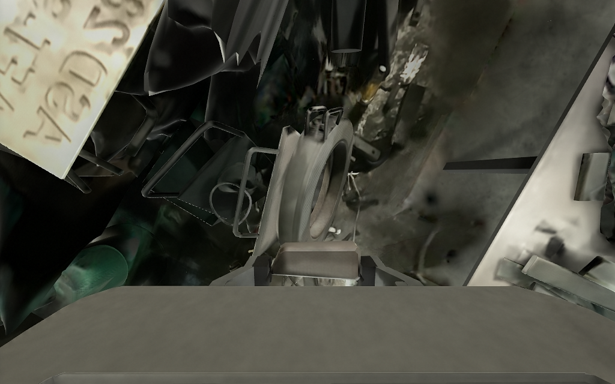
I want the one farther from the camera, the small grey block at column 590, row 179 or the metal plate at column 268, row 227.
The metal plate

Roughly how far is the small grey block at column 590, row 179 from the large grey ring at column 330, row 150 in the actual scene? Measure in inches.
About 17.3 inches

Before I do anything, I need to know how wide the small block at column 293, row 260 is. Measure in inches.
About 0.9 inches

Tell me the distance from the camera to the small block at column 293, row 260. Measure in inches.
About 4.9 inches

Camera distance of the long grey strip at column 596, row 273? Measure in inches.
About 9.4 inches

